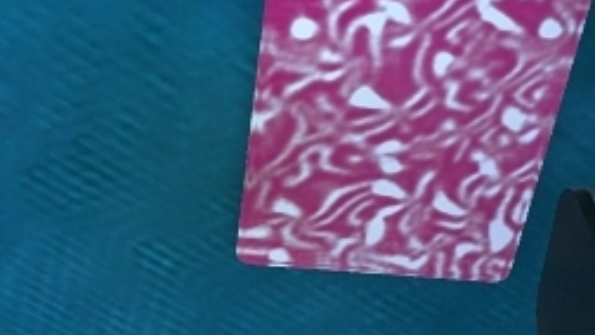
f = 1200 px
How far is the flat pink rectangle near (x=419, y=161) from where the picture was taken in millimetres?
235 millimeters

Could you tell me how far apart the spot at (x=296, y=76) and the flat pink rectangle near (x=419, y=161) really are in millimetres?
31 millimeters

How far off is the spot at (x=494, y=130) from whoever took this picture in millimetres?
231 millimeters

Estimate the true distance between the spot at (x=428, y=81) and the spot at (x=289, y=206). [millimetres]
39 millimeters

